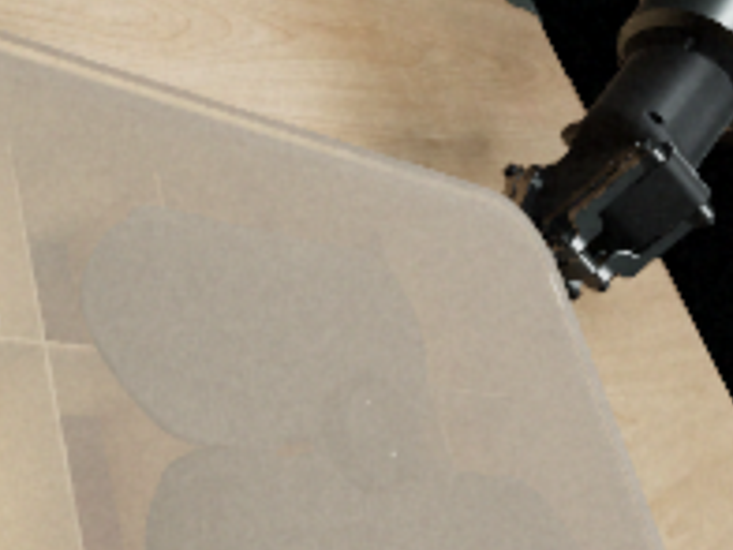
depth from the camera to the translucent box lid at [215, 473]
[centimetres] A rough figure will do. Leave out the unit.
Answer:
26
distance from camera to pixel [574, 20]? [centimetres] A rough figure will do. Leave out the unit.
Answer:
197
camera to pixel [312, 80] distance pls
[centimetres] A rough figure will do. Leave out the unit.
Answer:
55
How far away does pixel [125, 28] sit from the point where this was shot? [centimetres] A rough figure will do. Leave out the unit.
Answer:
45
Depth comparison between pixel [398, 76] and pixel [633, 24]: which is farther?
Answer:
pixel [398, 76]
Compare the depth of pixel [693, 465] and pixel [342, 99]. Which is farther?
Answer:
pixel [693, 465]
